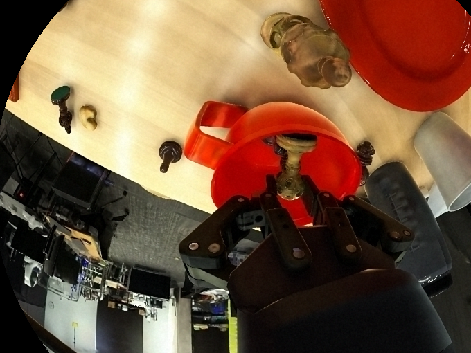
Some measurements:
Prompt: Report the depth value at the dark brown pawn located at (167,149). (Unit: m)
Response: 0.197

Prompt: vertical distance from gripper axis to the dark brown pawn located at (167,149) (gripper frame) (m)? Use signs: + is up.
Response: +0.026

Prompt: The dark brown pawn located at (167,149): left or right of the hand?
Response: left

